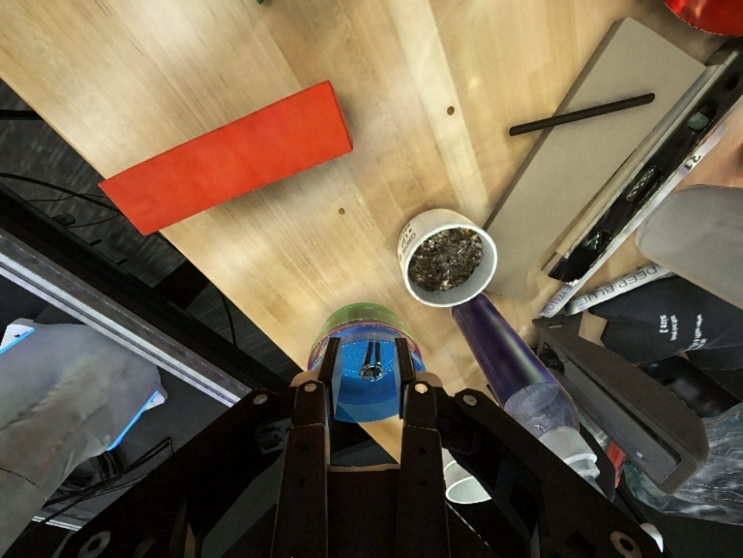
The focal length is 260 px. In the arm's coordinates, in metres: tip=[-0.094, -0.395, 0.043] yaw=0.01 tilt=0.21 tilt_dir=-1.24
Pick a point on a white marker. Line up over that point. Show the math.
White marker: pixel (585, 300)
Spot straight below the gripper: (360, 251)
Gap right in the image ≈ 0.265 m
Gap up in the image ≈ -0.066 m
Image right, in the arm's axes = (cos(yaw), sin(yaw)) = (cos(0.01), sin(0.01)) = (1.000, 0.010)
Image up, in the arm's axes = (-sin(yaw), cos(yaw)) = (-0.010, 1.000)
Move = gap right × image right + gap up × image up = 0.265 × (1.000, 0.010) + (-0.066) × (-0.010, 1.000) = (0.266, -0.063) m
Target = tip + move = (-0.094, -0.395) + (0.266, -0.063) = (0.172, -0.458) m
Distance to move = √(0.266² + (-0.063)²) = 0.273 m
Already lined up (within 0.02 m)? 0.273 ≥ 0.02, so no
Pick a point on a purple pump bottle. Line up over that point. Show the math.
Purple pump bottle: pixel (526, 397)
Spot straight below the gripper: (360, 251)
Gap right in the image ≈ 0.113 m
Gap up in the image ≈ -0.053 m
Image right, in the arm's axes = (cos(yaw), sin(yaw)) = (cos(0.01), sin(0.01)) = (1.000, 0.010)
Image up, in the arm's axes = (-sin(yaw), cos(yaw)) = (-0.010, 1.000)
Move = gap right × image right + gap up × image up = 0.113 × (1.000, 0.010) + (-0.053) × (-0.010, 1.000) = (0.114, -0.052) m
Target = tip + move = (-0.094, -0.395) + (0.114, -0.052) = (0.020, -0.447) m
Distance to move = √(0.114² + (-0.052)²) = 0.125 m
Already lined up (within 0.02 m)? 0.125 ≥ 0.02, so no
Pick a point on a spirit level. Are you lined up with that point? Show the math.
Spirit level: pixel (720, 101)
Spot straight below the gripper: (360, 251)
Gap right in the image ≈ 0.286 m
Gap up in the image ≈ 0.131 m
Image right, in the arm's axes = (cos(yaw), sin(yaw)) = (cos(0.01), sin(0.01)) = (1.000, 0.010)
Image up, in the arm's axes = (-sin(yaw), cos(yaw)) = (-0.010, 1.000)
Move = gap right × image right + gap up × image up = 0.286 × (1.000, 0.010) + 0.131 × (-0.010, 1.000) = (0.285, 0.134) m
Target = tip + move = (-0.094, -0.395) + (0.285, 0.134) = (0.191, -0.261) m
Distance to move = √(0.285² + 0.134²) = 0.315 m
Lined up (within 0.02 m)? 0.315 ≥ 0.02, so no
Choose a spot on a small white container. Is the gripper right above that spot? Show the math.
Small white container: pixel (421, 232)
Spot straight below the gripper: (360, 251)
Gap right in the image ≈ 0.048 m
Gap up in the image ≈ 0.038 m
Image right, in the arm's axes = (cos(yaw), sin(yaw)) = (cos(0.01), sin(0.01)) = (1.000, 0.010)
Image up, in the arm's axes = (-sin(yaw), cos(yaw)) = (-0.010, 1.000)
Move = gap right × image right + gap up × image up = 0.048 × (1.000, 0.010) + 0.038 × (-0.010, 1.000) = (0.048, 0.038) m
Target = tip + move = (-0.094, -0.395) + (0.048, 0.038) = (-0.046, -0.357) m
Distance to move = √(0.048² + 0.038²) = 0.061 m
Lined up (within 0.02 m)? 0.061 ≥ 0.02, so no
